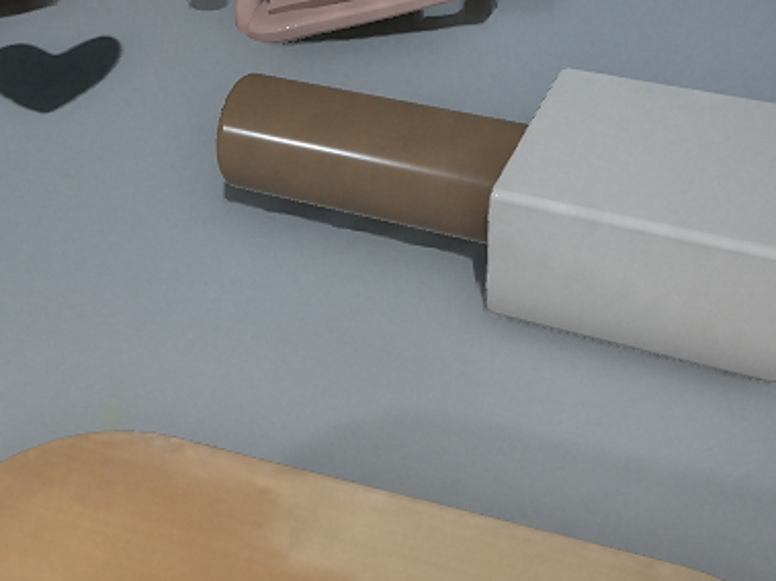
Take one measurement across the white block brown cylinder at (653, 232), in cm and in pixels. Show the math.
Physical span ≈ 3.5 cm
Edge pixels: (626, 345), (689, 88)
Span in pixels = √((689 - 626)² + (345 - 88)²) = 265 px
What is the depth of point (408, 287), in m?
0.17
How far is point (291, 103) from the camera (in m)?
0.17
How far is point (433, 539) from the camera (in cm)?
11.3
